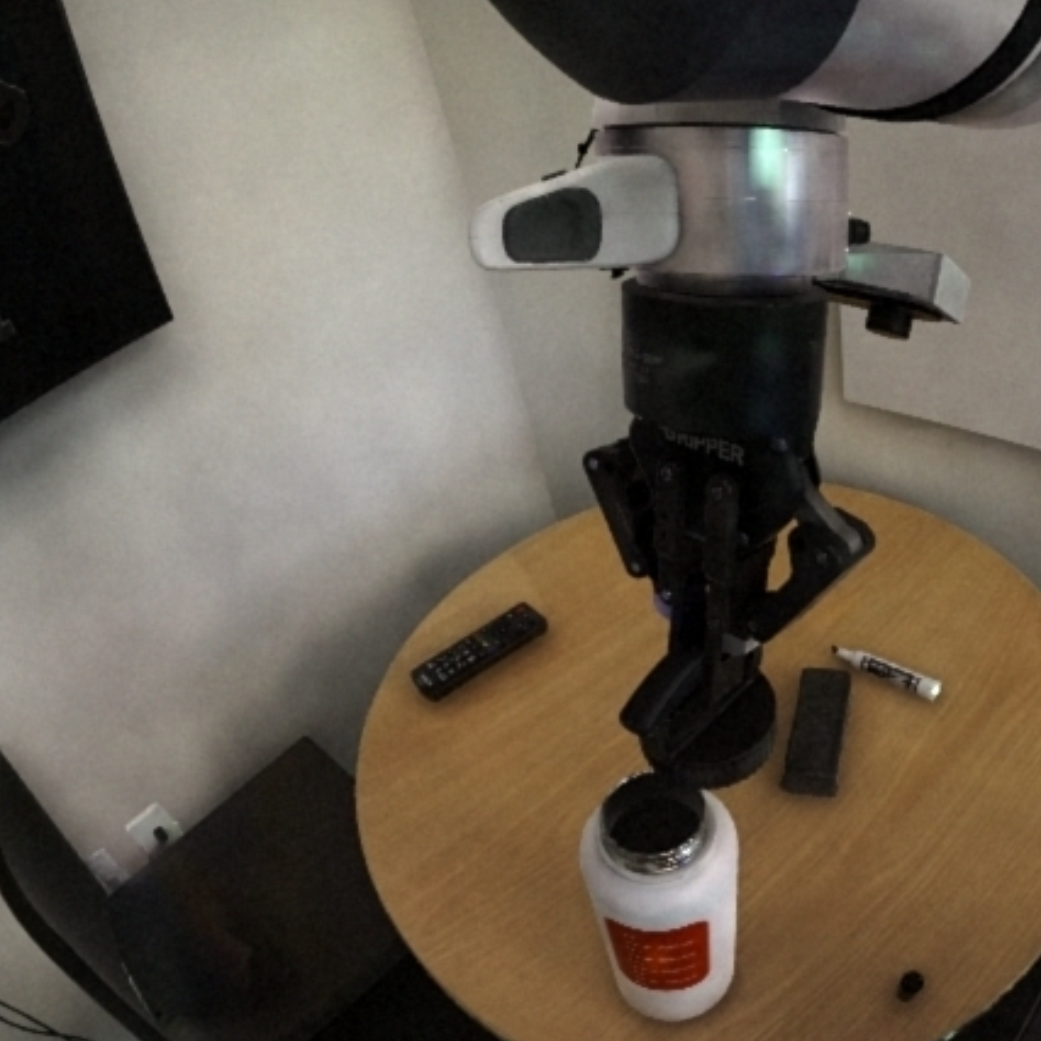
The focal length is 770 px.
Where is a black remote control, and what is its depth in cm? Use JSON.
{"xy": [444, 666], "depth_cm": 82.3}
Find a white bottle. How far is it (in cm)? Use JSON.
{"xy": [674, 900], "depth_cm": 37.2}
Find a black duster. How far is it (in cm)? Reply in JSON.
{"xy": [808, 764], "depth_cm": 60.1}
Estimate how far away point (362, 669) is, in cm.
129.8
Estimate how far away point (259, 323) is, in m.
0.98
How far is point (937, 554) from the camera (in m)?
0.78
